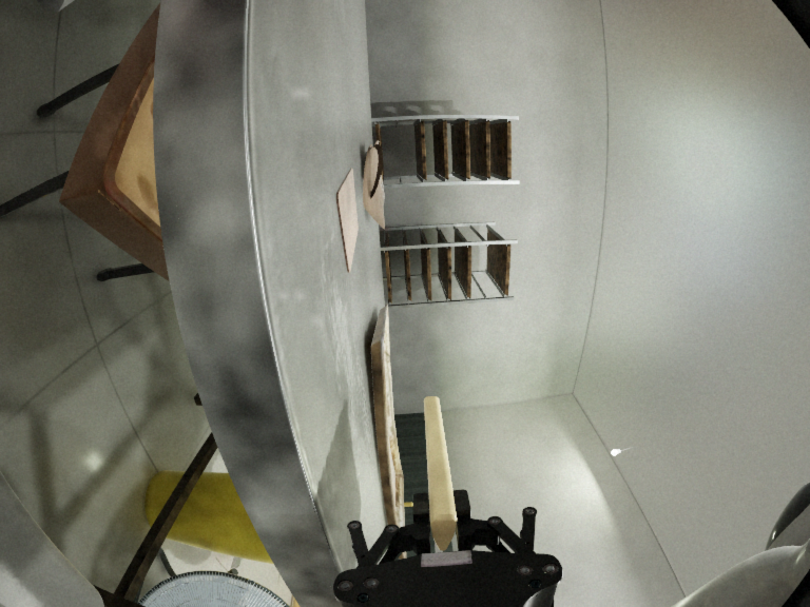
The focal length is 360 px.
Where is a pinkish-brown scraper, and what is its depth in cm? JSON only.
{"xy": [344, 217], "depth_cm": 34.2}
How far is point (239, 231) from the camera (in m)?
0.120
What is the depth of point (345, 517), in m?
0.227
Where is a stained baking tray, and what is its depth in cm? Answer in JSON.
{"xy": [381, 350], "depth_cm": 47.0}
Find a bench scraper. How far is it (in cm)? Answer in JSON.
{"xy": [445, 511], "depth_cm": 15.4}
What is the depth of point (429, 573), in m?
0.113
